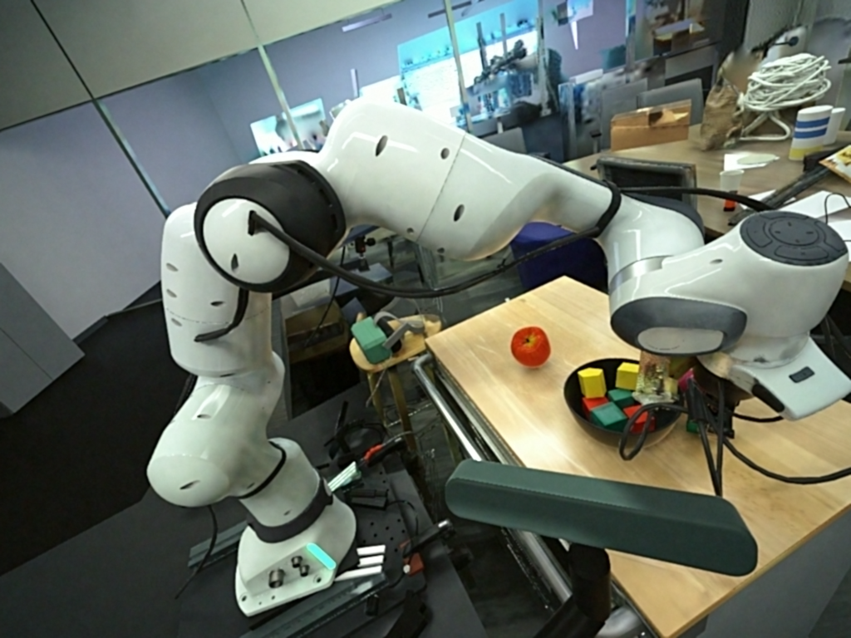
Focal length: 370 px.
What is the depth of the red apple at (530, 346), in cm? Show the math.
Physical size ~ 8.1 cm
Opposite edges: (530, 326), (530, 366)
Size in the image = 366 - 326 = 40 px
Depth = focal length * physical size / size in the image = 370 * 8.1 / 40 = 74.9 cm
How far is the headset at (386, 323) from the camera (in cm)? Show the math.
Physical size ~ 12.4 cm
Opposite edges: (379, 312), (401, 346)
Size in the image = sqrt((401 - 379)**2 + (346 - 312)**2) = 40 px
Depth = focal length * physical size / size in the image = 370 * 12.4 / 40 = 114.7 cm
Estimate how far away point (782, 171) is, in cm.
168.4
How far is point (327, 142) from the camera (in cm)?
31.9
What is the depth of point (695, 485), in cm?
51.2
